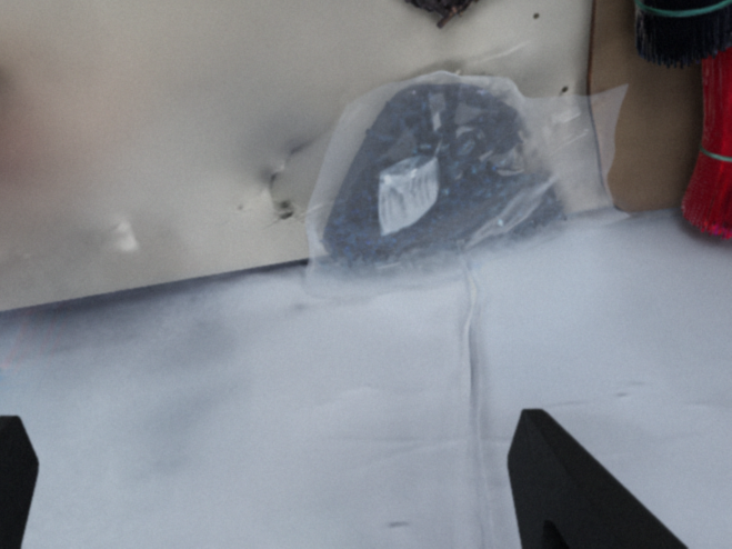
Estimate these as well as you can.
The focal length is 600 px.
Measured against the claw, the spot at pixel (68, 26) lies left.
Depth-wise, along the approach, the spot at pixel (442, 5) lies in front of the fingers by 25.9 centimetres.
In the photo, the spot at pixel (442, 5) is found to the right of the gripper.
